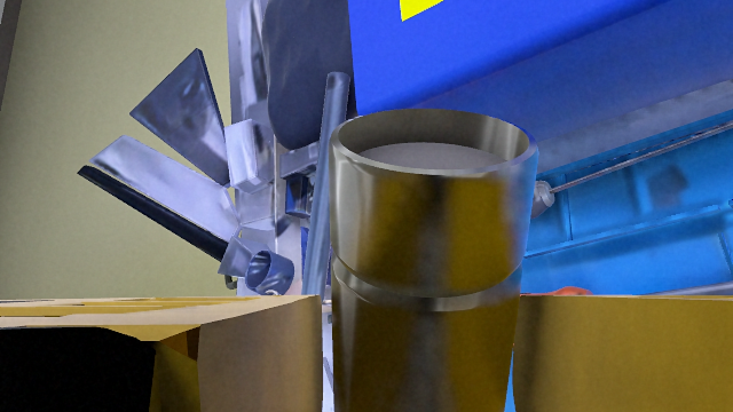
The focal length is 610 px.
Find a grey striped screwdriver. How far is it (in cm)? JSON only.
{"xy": [544, 198], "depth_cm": 32.2}
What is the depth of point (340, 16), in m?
0.44
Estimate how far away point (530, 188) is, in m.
0.06
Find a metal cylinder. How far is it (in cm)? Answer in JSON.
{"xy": [422, 242], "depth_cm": 5.4}
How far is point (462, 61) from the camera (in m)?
0.23
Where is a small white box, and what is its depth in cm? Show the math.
Location: (251, 155)
Endpoints: (248, 119), (251, 194)
Size in pixels = √((251 − 248)² + (194 − 119)²) = 75 px
Physical size ≈ 5.9 cm
Depth = focal length × physical size / size in pixels = 610 × 5.9 / 75 = 48.0 cm
